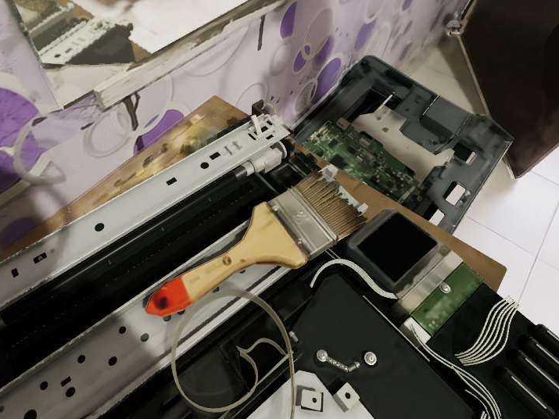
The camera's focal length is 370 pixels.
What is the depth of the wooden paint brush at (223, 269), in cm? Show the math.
Real size ≈ 17.9 cm
Edge pixels: (152, 315), (339, 197)
Apparent size = √((339 - 152)² + (315 - 197)²) = 221 px
Depth = focal length × real size / apparent size = 370 × 17.9 / 221 = 30.0 cm
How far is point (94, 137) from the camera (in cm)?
41.7
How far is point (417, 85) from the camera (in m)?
0.875
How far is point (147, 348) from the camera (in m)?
0.270
